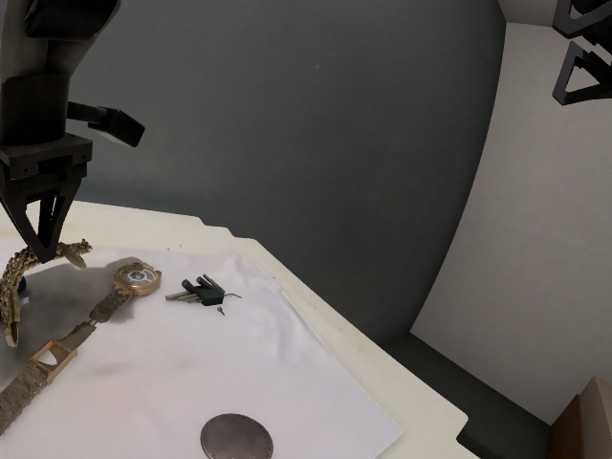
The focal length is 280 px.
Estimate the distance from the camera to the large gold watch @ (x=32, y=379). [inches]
Estimated at 4.1 inches.
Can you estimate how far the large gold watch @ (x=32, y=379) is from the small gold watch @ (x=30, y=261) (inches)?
Roughly 3.7 inches in a straight line.
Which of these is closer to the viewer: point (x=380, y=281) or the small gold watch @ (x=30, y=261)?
It looks like the small gold watch @ (x=30, y=261) is nearer.
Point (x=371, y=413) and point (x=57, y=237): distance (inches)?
Roughly 12.3 inches.
